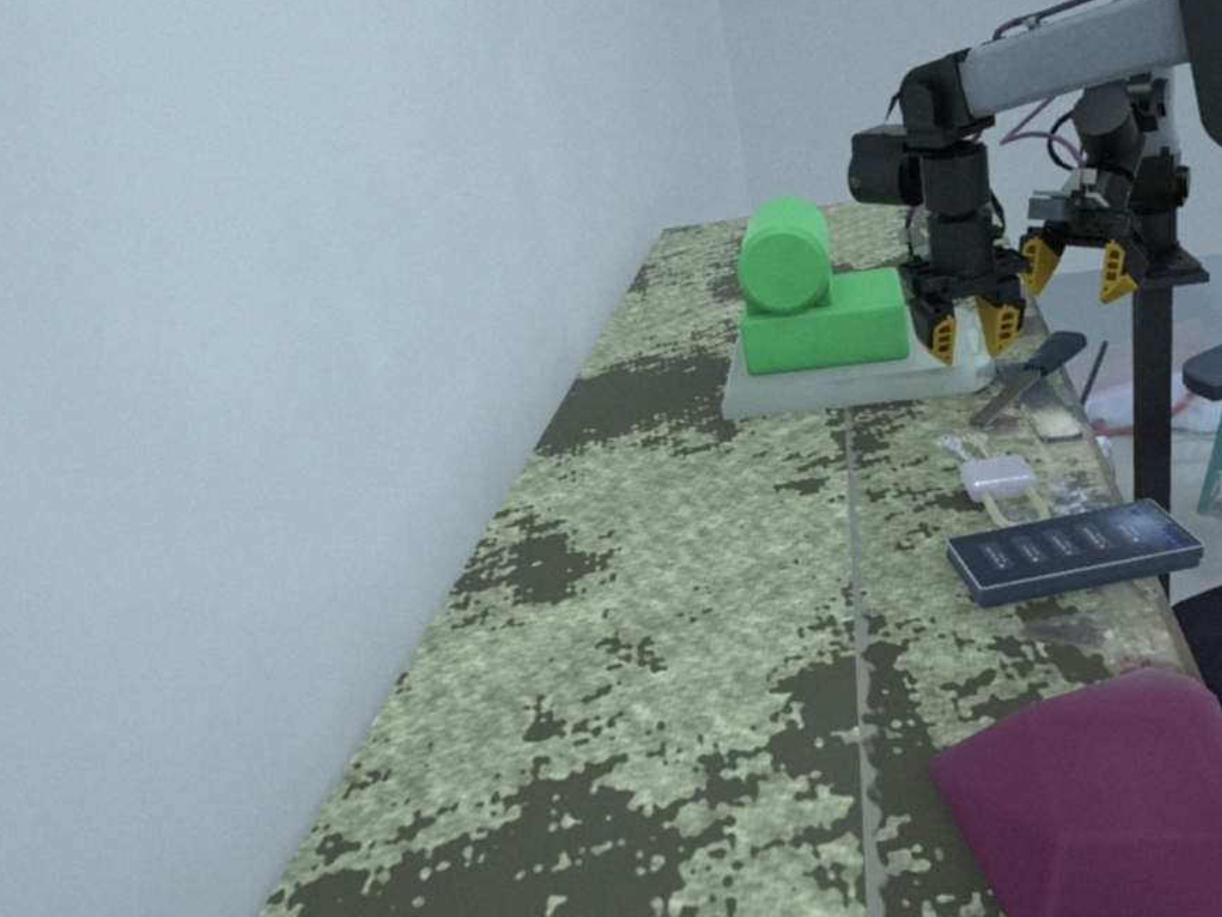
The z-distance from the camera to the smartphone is 71.5 cm.
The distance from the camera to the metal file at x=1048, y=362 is 104.7 cm.
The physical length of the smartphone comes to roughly 17.6 cm.
